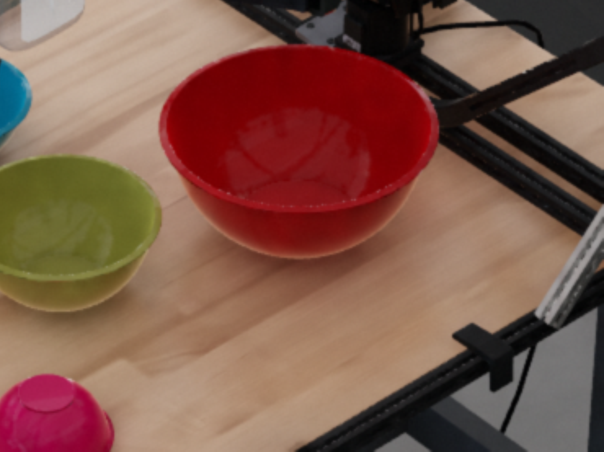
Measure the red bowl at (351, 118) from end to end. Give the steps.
True span ~ 24.6 cm
Opposite edges: (163, 150), (433, 150)
Span in pixels = 433 - 163 = 270 px
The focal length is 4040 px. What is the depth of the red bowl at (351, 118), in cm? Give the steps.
Depth = focal length * true span / span in pixels = 4040 * 24.6 / 270 = 368.1 cm
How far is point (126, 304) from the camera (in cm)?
369.3
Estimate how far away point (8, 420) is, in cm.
350.8
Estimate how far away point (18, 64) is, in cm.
399.5
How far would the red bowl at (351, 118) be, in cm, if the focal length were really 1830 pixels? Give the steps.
Depth = focal length * true span / span in pixels = 1830 * 24.6 / 270 = 166.7 cm
